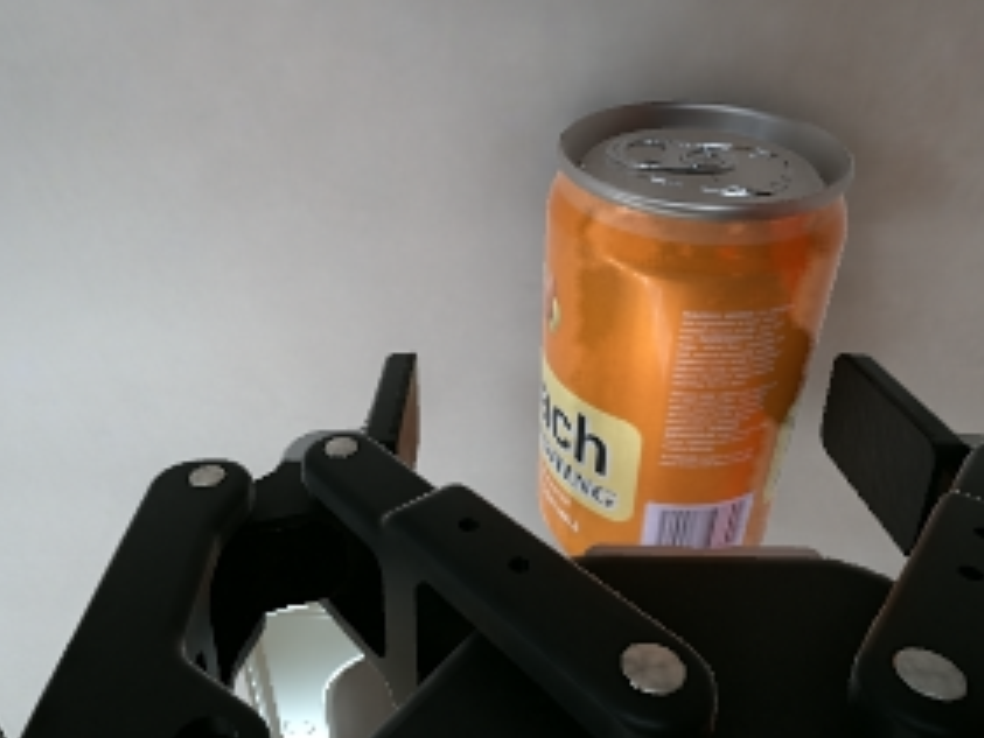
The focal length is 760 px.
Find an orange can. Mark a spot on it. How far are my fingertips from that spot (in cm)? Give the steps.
Where the fingertips would meet: pixel (614, 368), depth ≈ 17.1 cm
Orange can: pixel (705, 218), depth ≈ 12.1 cm
Ahead = object depth - fingertip depth = 12.1 - 17.1 = -5.0 cm
Right of the fingertips ≈ 0.6 cm
Down from the fingertips ≈ -2.7 cm
Straight-line distance = sqrt(ahead^2 + right^2 + down^2) = sqrt((-5.0)^2 + 0.6^2 + (-2.7)^2) = 5.7 cm
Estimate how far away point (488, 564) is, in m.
0.08
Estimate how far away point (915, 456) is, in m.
0.12
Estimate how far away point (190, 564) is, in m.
0.09
